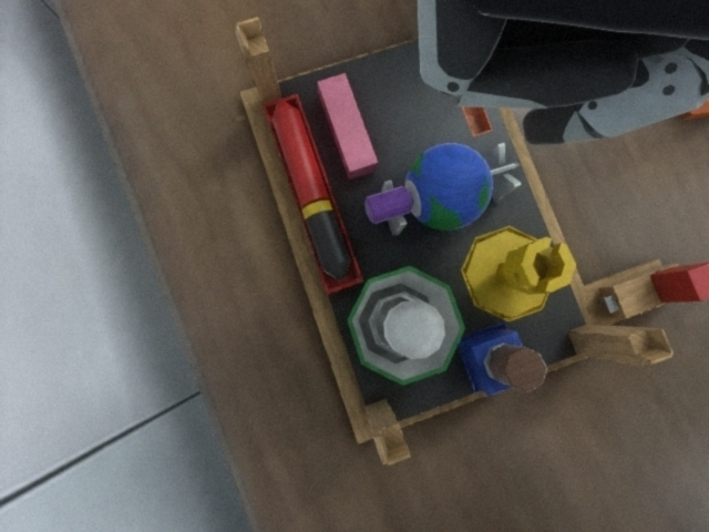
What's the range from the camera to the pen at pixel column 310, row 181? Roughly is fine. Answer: Around 0.22 meters
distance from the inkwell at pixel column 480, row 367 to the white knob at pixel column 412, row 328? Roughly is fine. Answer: Around 0.06 meters
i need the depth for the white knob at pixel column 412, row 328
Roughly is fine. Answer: Around 0.19 meters
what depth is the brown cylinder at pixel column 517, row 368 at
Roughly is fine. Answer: Around 0.19 meters
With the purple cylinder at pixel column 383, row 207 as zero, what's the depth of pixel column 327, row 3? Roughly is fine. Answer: Around 0.07 meters
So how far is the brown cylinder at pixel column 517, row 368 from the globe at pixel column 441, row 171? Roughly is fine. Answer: Around 0.10 meters
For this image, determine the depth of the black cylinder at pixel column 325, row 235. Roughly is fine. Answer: Around 0.22 meters
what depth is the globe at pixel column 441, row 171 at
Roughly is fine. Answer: Around 0.20 meters
